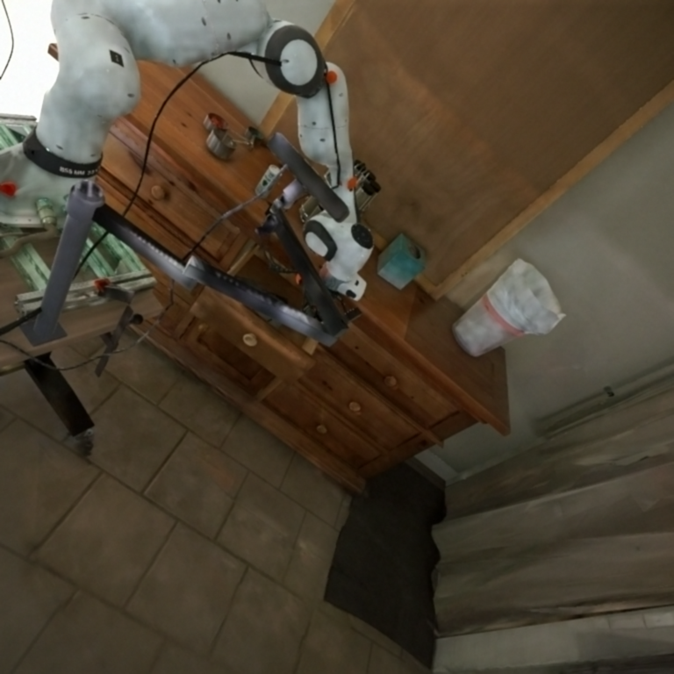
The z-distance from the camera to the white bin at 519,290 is 140 cm.
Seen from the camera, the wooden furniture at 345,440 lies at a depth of 182 cm.
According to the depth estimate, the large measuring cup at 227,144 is 134 cm from the camera.
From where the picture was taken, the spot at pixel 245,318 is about 122 cm away.
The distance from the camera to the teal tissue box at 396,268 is 149 cm.
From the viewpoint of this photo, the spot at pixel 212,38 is 73 cm away.
